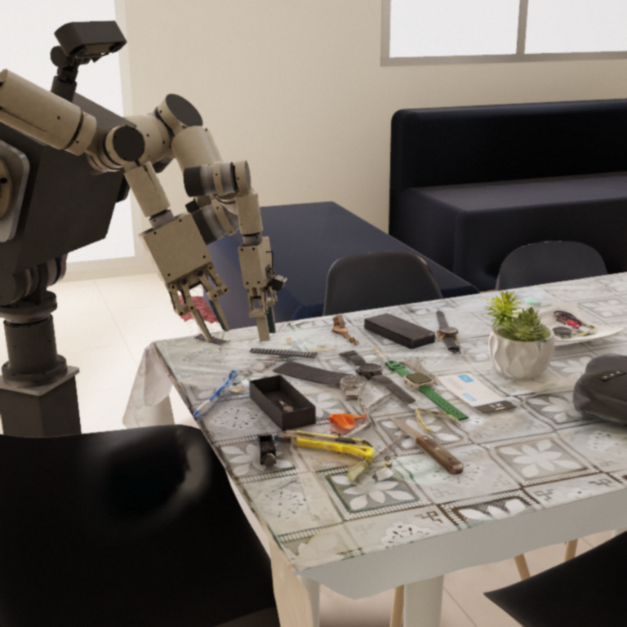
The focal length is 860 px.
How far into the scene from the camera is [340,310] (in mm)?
2140

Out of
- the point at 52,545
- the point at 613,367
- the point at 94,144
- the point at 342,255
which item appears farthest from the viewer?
the point at 342,255

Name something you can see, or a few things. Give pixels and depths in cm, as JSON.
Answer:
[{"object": "black box", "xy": [301, 408], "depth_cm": 147.6}, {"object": "yellow utility knife", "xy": [303, 440], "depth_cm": 135.4}, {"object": "white pot", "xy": [515, 344], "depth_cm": 156.1}, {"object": "silver watch", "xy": [355, 386], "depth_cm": 154.1}, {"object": "black watch", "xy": [375, 374], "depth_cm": 160.6}]

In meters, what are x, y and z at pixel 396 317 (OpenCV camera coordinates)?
(0.179, 0.008, 1.859)

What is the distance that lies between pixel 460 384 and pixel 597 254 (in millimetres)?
958

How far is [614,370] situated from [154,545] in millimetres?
896

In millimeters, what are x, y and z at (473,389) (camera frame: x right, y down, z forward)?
(291, 137, 1557)

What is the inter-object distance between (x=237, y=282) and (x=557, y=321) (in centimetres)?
194.5

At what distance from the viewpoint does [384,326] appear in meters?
1.803

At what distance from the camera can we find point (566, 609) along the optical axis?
4.943 feet

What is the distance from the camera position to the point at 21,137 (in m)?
1.495

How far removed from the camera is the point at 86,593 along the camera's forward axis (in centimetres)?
155.4

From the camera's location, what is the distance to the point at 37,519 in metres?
1.567

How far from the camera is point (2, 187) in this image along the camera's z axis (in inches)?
58.53

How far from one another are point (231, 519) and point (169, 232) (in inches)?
26.49

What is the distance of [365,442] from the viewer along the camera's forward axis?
133.8cm

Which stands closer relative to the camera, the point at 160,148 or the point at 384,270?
the point at 160,148

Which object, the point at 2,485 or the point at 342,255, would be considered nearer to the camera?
the point at 2,485
